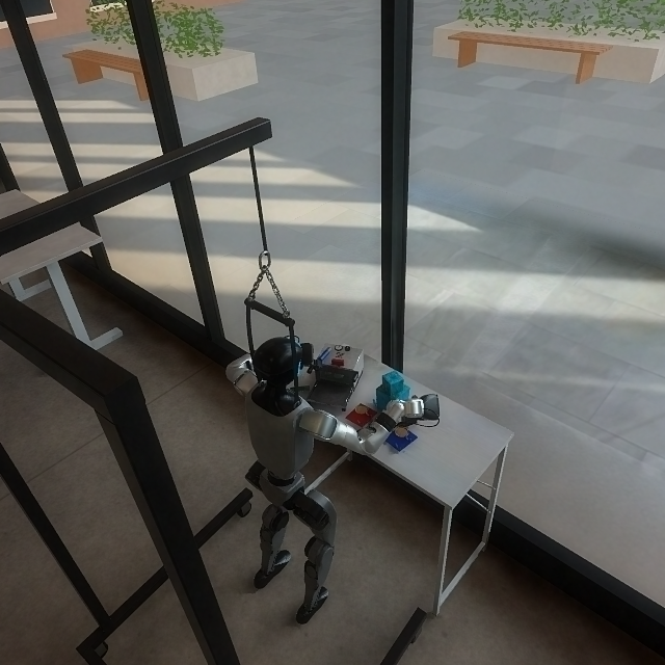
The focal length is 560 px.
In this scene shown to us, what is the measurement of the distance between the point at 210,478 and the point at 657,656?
6.561ft

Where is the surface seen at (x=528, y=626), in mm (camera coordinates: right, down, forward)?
(755, 1131, 2157)

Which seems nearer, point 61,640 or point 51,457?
point 61,640

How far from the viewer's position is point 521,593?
2.257m

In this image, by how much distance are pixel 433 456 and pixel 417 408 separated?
25.1 cm

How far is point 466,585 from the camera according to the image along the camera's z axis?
7.533 ft

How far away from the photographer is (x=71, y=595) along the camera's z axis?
2352 mm

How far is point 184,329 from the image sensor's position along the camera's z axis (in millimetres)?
3591

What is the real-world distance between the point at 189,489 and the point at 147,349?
1223mm

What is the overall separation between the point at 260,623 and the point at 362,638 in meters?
0.406

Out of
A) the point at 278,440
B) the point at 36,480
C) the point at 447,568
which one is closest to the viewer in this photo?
the point at 278,440

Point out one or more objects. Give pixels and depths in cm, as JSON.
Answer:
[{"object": "blue board", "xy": [400, 441], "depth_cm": 195.7}, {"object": "silver metal box", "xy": [340, 386], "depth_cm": 216.8}]

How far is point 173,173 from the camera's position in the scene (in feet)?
3.514

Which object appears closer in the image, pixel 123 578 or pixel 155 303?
pixel 123 578

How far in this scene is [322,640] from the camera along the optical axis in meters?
2.156

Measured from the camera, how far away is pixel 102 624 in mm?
2068

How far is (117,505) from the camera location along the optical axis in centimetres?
269.8

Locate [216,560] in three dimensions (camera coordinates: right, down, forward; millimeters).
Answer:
(-506, 995, 2443)
